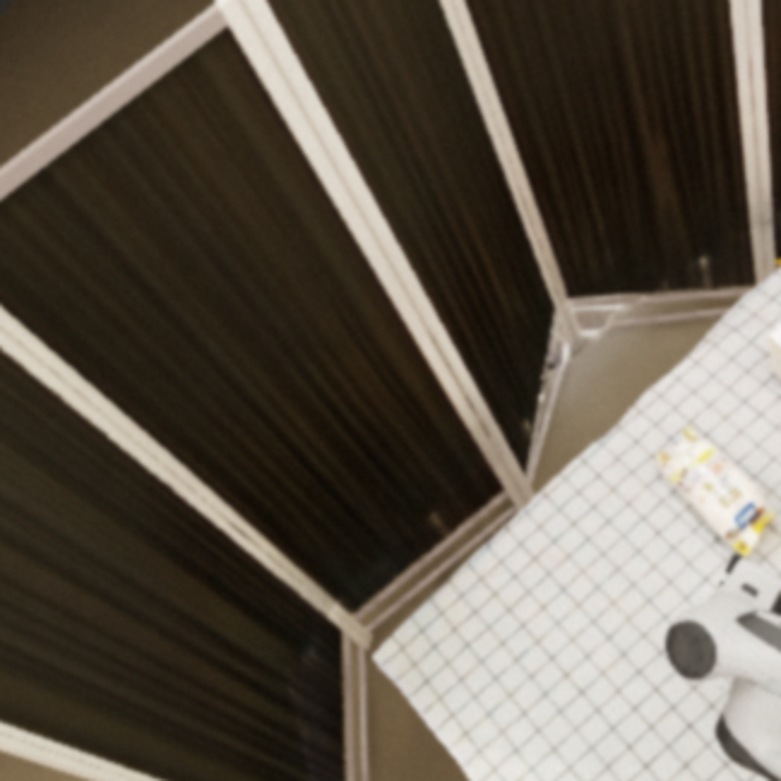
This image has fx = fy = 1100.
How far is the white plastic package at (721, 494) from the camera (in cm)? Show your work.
Real size ≈ 21.1 cm
Edges: (674, 447), (760, 533)
Size in the image = √((760 − 674)² + (533 − 447)²) = 122 px
Depth = focal length × real size / size in the image = 1100 × 21.1 / 122 = 190.2 cm
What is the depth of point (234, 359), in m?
1.87
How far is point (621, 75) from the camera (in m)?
2.19
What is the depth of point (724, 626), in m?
1.32
